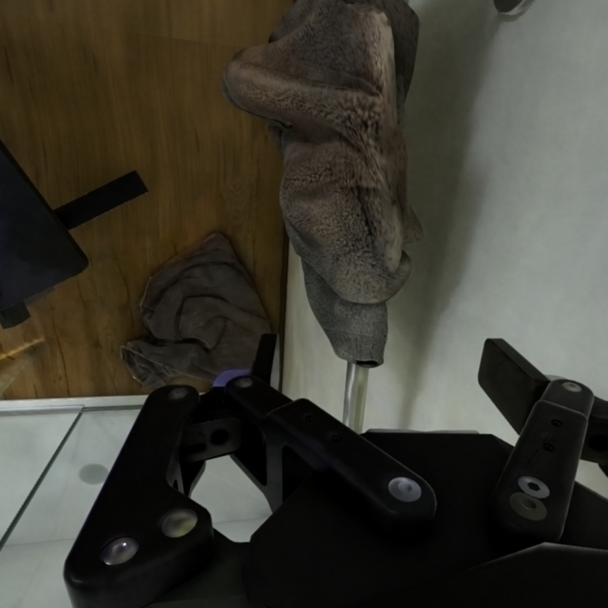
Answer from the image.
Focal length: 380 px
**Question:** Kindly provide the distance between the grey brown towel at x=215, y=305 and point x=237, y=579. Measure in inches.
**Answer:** 52 inches.

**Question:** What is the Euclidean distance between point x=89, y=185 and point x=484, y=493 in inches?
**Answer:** 56 inches.

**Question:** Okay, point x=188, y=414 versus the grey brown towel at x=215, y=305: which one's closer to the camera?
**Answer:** Point x=188, y=414.

